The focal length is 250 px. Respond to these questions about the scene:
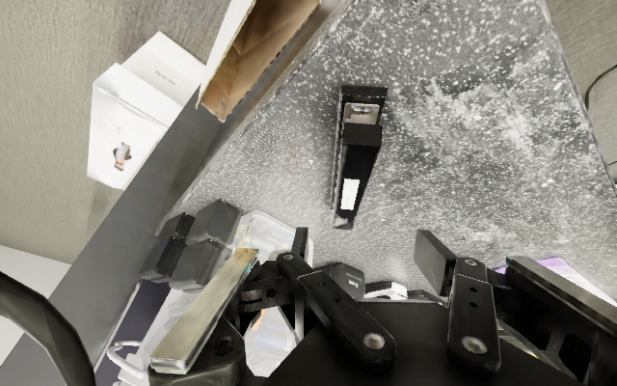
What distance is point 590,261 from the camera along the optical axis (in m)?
0.362

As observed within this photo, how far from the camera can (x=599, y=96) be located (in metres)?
1.001

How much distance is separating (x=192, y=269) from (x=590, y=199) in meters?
0.453

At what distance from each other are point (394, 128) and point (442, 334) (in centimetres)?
18.1

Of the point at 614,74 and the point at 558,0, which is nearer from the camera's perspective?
the point at 558,0

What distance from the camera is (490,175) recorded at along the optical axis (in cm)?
25.2

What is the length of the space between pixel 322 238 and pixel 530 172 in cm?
28.1

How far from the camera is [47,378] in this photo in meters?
0.362

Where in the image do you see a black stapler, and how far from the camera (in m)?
(359,137), 0.168 m

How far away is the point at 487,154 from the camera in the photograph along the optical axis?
0.232 meters

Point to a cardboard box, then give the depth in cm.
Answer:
[275, 26], 48.3 cm

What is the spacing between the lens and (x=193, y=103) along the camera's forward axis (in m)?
0.703

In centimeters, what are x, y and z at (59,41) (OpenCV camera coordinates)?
(-112.6, -68.6, 112.8)

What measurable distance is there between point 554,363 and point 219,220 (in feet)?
1.094

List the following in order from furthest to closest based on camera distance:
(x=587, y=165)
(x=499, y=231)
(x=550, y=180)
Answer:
(x=499, y=231), (x=550, y=180), (x=587, y=165)

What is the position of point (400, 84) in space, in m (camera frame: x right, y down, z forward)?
(0.070, -0.082, 0.189)

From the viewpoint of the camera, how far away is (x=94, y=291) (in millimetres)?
429

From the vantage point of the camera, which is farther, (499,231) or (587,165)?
(499,231)

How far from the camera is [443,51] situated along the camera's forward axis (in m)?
0.167
